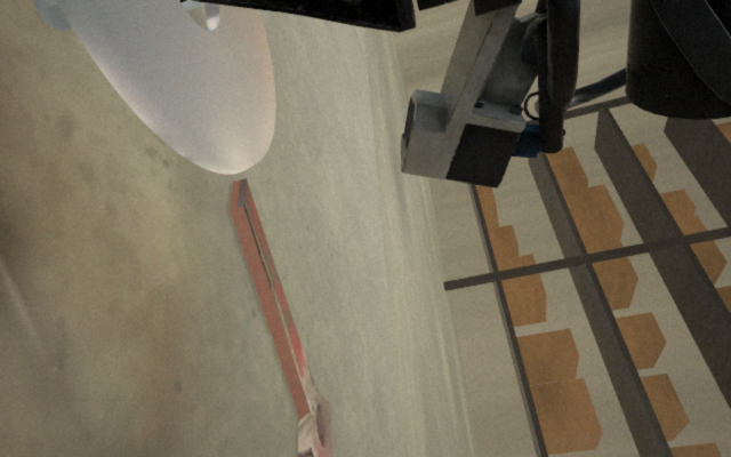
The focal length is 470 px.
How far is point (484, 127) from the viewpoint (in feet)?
0.624

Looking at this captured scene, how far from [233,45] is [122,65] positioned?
7.0 centimetres

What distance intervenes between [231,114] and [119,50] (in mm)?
50

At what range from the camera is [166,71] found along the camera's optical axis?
0.119 m

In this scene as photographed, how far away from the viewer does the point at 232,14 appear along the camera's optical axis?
17.0 centimetres

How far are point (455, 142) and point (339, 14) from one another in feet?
0.232

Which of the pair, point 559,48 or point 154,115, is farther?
point 559,48

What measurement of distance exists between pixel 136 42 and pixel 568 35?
0.123 meters

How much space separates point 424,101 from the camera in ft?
0.640

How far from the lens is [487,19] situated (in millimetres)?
164

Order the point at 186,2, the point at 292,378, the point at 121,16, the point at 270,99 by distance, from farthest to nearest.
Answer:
the point at 292,378, the point at 270,99, the point at 186,2, the point at 121,16

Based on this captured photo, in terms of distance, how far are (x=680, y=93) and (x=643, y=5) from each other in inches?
1.41

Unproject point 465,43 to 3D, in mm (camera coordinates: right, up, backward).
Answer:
(40, 74, -187)

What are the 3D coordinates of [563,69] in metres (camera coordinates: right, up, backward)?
(0.066, 0.053, -0.155)

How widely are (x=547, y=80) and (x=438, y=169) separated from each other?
5.6 centimetres

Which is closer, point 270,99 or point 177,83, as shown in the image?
point 177,83

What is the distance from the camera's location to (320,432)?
41.0 cm

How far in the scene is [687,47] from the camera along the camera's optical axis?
152 mm

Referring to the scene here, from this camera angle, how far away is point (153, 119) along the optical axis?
0.367ft

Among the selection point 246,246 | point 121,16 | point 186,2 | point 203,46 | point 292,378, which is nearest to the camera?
point 121,16

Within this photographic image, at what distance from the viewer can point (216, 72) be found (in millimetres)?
147

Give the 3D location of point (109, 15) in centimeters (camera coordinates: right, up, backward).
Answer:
(-5.6, 4.6, -10.1)

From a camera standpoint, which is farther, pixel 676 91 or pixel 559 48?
pixel 676 91
